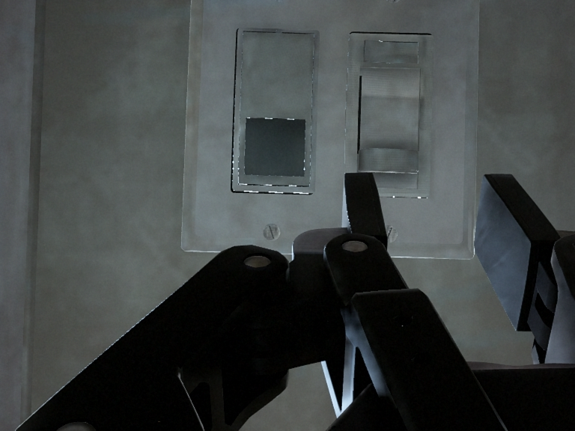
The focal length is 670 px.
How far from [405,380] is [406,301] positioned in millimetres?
18

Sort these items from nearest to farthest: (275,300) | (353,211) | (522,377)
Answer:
(522,377), (275,300), (353,211)

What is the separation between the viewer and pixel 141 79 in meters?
0.273

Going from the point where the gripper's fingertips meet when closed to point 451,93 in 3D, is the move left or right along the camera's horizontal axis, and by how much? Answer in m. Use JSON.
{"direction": "right", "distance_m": 0.031}

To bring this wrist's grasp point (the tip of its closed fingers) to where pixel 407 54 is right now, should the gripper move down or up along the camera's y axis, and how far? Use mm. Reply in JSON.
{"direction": "up", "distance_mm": 62}

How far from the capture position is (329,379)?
12.6 centimetres

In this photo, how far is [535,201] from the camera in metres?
0.269

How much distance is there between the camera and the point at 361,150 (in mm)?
262

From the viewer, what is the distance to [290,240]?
10.38 inches

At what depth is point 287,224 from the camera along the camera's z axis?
26.4 cm

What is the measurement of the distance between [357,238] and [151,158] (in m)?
0.162

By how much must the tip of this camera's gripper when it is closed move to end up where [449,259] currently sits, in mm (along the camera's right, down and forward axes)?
(30, 19, 97)

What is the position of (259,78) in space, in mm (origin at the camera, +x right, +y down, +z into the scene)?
(-11, -54, 266)

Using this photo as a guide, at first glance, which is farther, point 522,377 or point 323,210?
point 323,210

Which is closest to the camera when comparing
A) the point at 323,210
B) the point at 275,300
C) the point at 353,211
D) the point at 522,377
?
the point at 522,377

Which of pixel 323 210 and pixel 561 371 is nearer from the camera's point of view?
pixel 561 371

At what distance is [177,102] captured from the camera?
0.895ft

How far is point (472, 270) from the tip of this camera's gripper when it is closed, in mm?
107

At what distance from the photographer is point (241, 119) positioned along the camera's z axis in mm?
265

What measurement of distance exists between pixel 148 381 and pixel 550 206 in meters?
0.218

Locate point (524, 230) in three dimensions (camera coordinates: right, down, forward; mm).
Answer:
(49, 3, 138)

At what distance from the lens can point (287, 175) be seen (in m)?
0.265

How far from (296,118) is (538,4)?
11.0cm

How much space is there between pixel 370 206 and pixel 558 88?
16.1 cm

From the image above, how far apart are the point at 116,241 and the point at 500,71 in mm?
170

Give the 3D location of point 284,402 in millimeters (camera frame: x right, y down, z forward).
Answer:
(-1, 75, 266)
